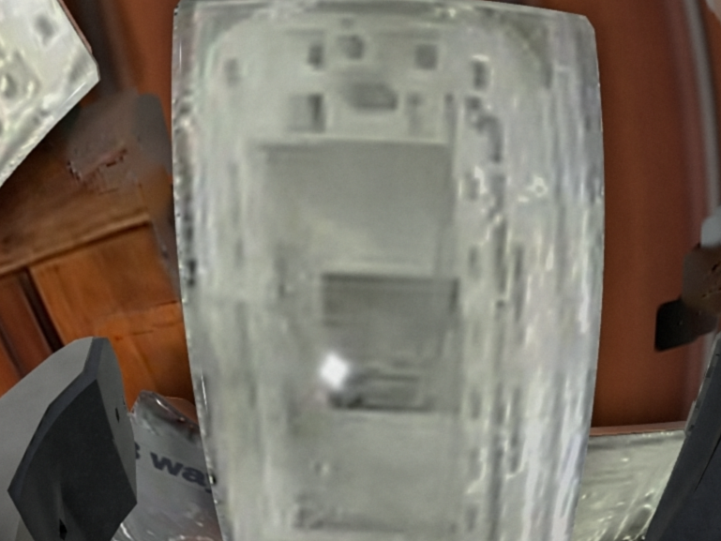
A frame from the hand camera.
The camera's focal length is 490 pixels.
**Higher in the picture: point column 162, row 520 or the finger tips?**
In the picture, the finger tips appear higher than point column 162, row 520.

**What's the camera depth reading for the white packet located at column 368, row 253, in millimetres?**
The camera's distance to the white packet located at column 368, row 253 comes out to 81 millimeters.

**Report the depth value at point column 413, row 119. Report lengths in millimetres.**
By my estimate, point column 413, row 119 is 79 millimeters from the camera.

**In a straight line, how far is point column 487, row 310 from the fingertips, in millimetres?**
Point column 487, row 310 lies roughly 17 millimeters from the fingertips.

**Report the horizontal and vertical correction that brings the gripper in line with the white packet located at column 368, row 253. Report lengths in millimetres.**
To center the white packet located at column 368, row 253 on the tool axis, the gripper moves 7 millimeters to the left and 16 millimeters up.

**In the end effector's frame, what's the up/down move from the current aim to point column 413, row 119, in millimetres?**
Looking through the wrist camera, the vertical separation between the gripper's forward line and point column 413, row 119 is 38 millimeters up.

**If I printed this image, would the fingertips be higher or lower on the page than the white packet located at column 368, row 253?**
In the image, the fingertips appear lower than the white packet located at column 368, row 253.

